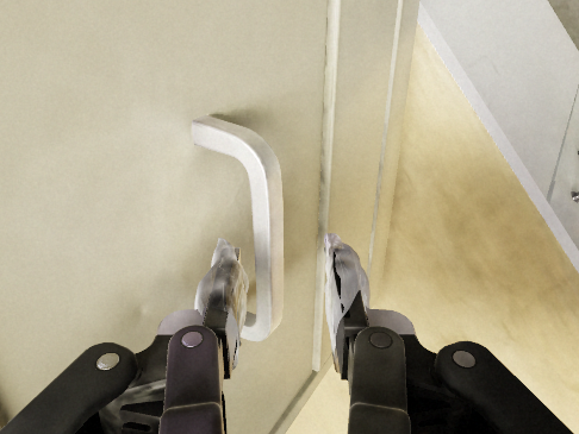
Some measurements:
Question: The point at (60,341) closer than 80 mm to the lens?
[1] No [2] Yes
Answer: 1

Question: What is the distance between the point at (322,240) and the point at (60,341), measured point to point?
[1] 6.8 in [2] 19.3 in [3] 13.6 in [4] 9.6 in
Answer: 1

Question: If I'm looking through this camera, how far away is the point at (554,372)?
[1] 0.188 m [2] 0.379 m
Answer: 2

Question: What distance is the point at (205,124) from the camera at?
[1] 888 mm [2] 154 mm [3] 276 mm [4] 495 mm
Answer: 2

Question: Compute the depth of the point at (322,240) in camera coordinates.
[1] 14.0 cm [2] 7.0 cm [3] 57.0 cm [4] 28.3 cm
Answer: 4

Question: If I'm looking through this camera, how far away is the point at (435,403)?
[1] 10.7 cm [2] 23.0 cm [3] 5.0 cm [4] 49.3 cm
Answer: 1

